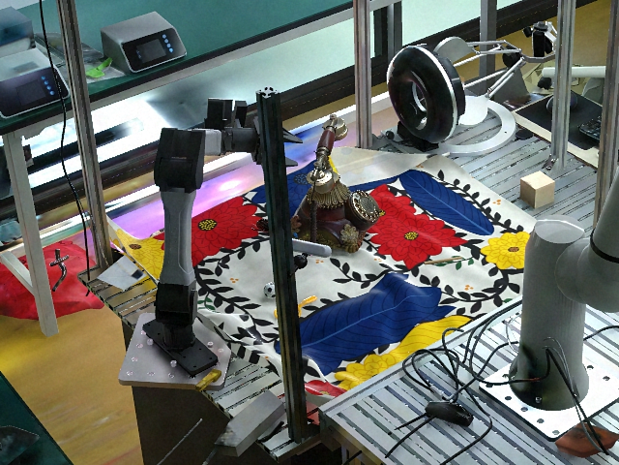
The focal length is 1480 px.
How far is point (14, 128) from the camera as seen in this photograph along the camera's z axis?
4.010m

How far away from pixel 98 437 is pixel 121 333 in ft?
1.472

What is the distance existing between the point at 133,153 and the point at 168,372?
6.822 ft

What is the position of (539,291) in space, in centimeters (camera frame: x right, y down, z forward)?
(42.3, 10.8, 273.0)

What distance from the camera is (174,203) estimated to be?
3.038m

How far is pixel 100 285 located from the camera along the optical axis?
11.131ft

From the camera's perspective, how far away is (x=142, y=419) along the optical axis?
365.9 centimetres

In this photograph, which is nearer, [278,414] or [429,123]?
[278,414]

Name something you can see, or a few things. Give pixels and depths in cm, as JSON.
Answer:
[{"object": "instrument", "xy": [156, 39], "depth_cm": 422.4}, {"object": "large wooden block", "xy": [537, 193], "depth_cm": 353.1}, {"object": "thick black ring", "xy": [415, 84], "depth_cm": 378.0}, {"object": "long grey block", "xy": [255, 413], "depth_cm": 296.7}]

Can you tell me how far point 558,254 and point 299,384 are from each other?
1.853ft

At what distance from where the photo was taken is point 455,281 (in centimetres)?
333.8

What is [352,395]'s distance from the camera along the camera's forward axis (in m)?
2.937

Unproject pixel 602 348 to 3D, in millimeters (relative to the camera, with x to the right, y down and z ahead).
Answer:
(596, 235, 3016)

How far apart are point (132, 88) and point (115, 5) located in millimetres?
479

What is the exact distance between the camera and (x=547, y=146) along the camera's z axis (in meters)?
3.784

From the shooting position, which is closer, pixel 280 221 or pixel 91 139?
pixel 280 221

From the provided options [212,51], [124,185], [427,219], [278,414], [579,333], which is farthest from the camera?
[124,185]

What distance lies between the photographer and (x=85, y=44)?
14.205 ft
